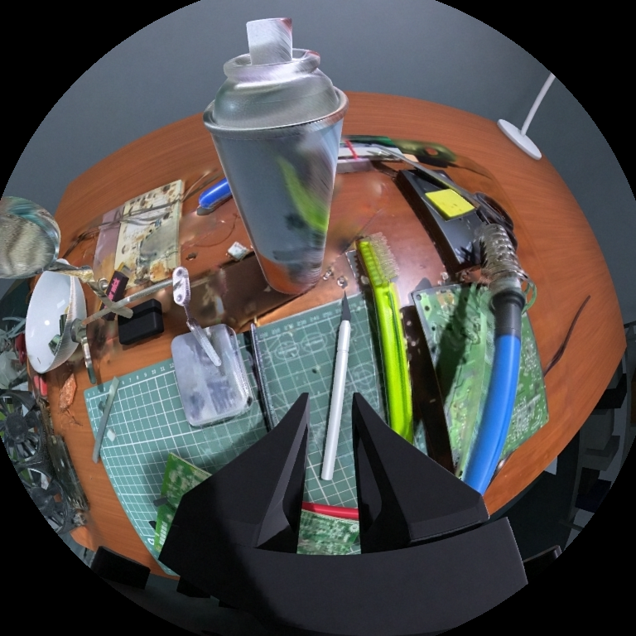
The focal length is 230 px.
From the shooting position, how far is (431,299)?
15.3cm

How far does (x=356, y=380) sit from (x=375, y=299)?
59 millimetres

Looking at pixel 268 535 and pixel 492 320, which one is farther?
pixel 492 320

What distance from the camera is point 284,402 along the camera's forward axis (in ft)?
0.505

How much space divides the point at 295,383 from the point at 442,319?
0.114 metres

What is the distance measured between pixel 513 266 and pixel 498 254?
18 mm

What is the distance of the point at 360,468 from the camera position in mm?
80

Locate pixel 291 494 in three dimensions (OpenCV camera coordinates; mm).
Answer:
(-11, 70, 73)

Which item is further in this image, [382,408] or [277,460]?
[382,408]

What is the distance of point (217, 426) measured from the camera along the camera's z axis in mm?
147

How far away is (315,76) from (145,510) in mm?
302

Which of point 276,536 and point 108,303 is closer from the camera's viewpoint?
point 276,536

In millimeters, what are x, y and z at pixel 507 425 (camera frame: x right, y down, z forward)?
(90, 51, 77)

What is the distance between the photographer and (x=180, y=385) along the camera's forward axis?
14.0 cm

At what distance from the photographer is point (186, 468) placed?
125 mm

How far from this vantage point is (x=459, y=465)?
125 millimetres

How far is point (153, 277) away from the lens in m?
0.161
